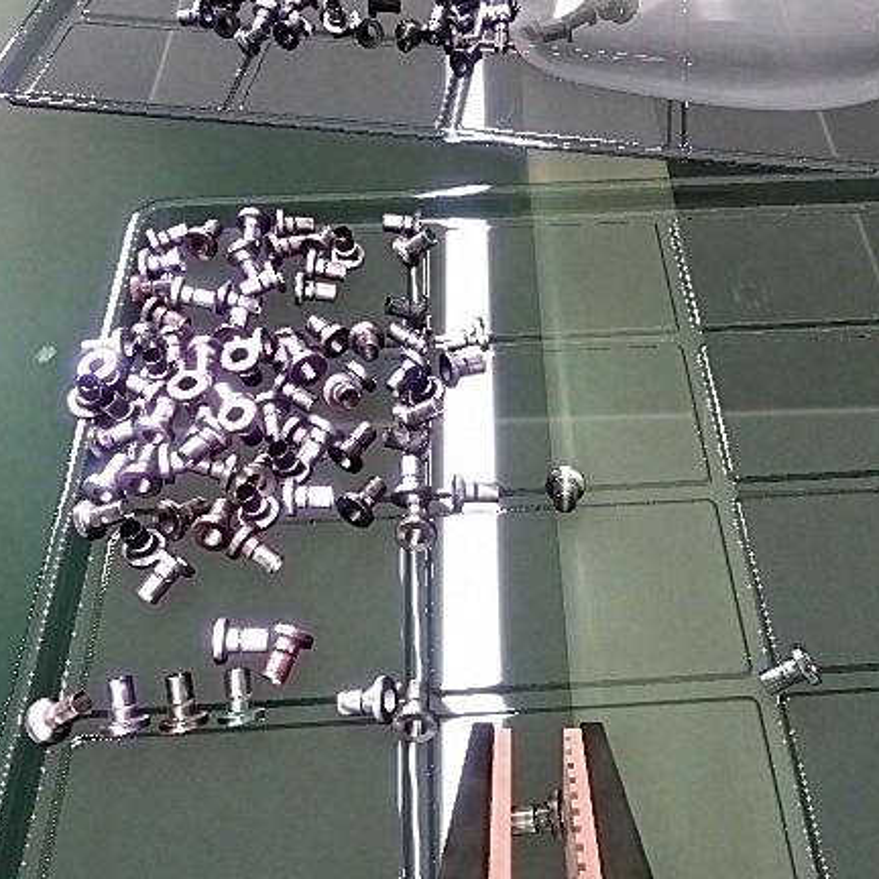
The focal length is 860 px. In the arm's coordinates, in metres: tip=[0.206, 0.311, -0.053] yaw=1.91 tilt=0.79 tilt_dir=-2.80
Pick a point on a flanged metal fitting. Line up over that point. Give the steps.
Flanged metal fitting: at (47, 719)
Where the gripper would land: (536, 792)
Gap right in the picture ≈ -0.095 m
Gap up in the picture ≈ 0.012 m
Picture right, in the arm's axes = (cos(yaw), sin(yaw)) = (cos(1.91), sin(1.91)) = (-0.333, 0.943)
Picture up, in the arm's axes = (-sin(yaw), cos(yaw)) = (-0.943, -0.333)
Move = gap right × picture right + gap up × picture up = -0.095 × (-0.333, 0.943) + 0.012 × (-0.943, -0.333) = (0.020, -0.094) m
New position = tip + move = (0.206, 0.311) + (0.020, -0.094) = (0.226, 0.217) m
Length of the move = √(0.020² + (-0.094)²) = 0.096 m
Lined up before moving (within 0.02 m)? 0.096 ≥ 0.02, so no
